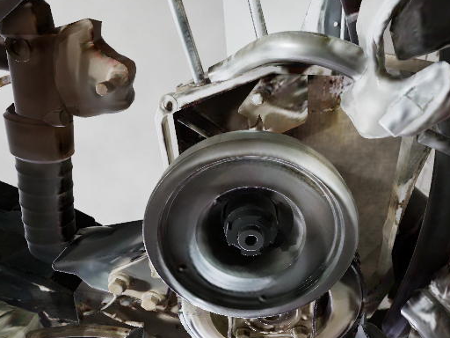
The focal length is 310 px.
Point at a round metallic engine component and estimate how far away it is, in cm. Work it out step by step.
Location: (322, 207)
Edges: (143, 224), (359, 224)
Span in pixels = 359 - 143 = 216 px
Physical span ≈ 10.2 cm
Distance from the camera = focal length × physical span / span in pixels = 310 × 10.2 / 216 = 14.6 cm
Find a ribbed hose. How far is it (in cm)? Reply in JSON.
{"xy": [42, 238], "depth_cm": 26.6}
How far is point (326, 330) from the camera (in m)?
0.221
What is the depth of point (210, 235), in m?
0.175
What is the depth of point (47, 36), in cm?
19.7
